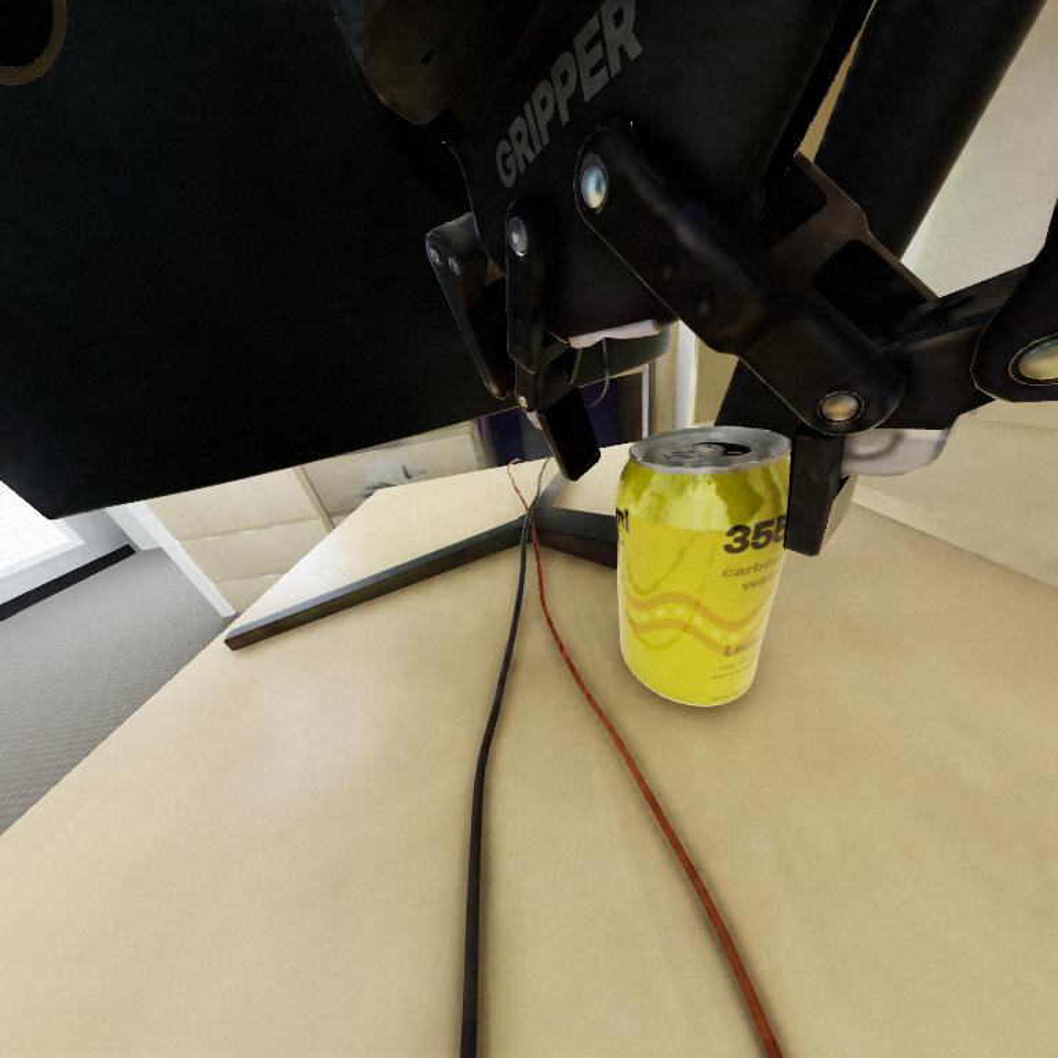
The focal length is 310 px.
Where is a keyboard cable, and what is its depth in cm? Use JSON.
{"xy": [471, 991], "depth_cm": 9.0}
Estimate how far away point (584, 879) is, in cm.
11.1
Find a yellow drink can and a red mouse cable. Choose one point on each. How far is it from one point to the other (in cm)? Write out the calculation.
Yellow drink can: pixel (696, 493), depth ≈ 10.1 cm
Red mouse cable: pixel (758, 1010), depth ≈ 8.2 cm
Difference across the image ≈ 13.9 cm
Depth difference = 10.1 − 8.2 = 1.9 cm
Distance = √(difference across the image² + depth difference²) = √(13.9² + 1.9²) = 14.0 cm
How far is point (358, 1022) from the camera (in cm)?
9.3
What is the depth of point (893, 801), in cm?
11.4
